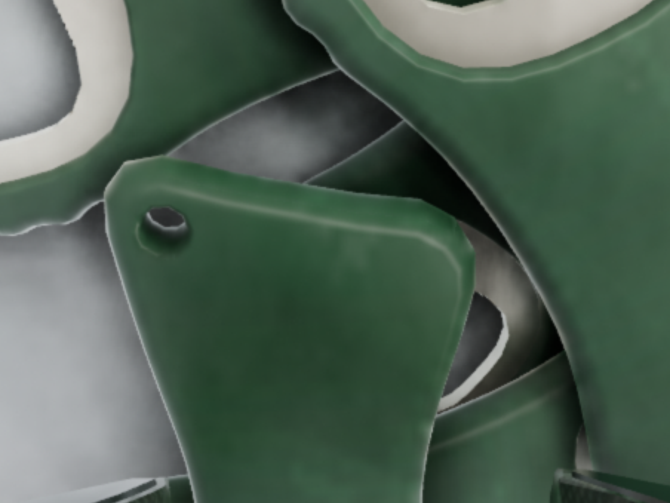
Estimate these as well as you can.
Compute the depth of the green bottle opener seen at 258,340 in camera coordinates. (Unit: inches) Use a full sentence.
Looking through the camera, the green bottle opener seen at 258,340 is about 3.3 in away.
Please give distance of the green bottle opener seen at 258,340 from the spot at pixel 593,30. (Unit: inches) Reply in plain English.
Straight-line distance, the green bottle opener seen at 258,340 to the spot at pixel 593,30: 1.7 in.
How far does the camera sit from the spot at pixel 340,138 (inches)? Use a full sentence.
From the look of it, the spot at pixel 340,138 is 3.7 in from the camera.
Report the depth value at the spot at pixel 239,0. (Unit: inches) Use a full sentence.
The distance from the camera to the spot at pixel 239,0 is 3.0 in.
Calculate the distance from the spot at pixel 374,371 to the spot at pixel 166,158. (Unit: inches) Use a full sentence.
The spot at pixel 374,371 and the spot at pixel 166,158 sit about 1.2 in from each other.
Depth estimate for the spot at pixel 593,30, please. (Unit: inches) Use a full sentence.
The distance between the lens and the spot at pixel 593,30 is 2.9 in.
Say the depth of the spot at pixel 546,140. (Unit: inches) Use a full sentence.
Seen from the camera, the spot at pixel 546,140 lies at a depth of 3.0 in.
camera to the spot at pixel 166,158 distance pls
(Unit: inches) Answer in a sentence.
The distance between the camera and the spot at pixel 166,158 comes out to 3.0 in.
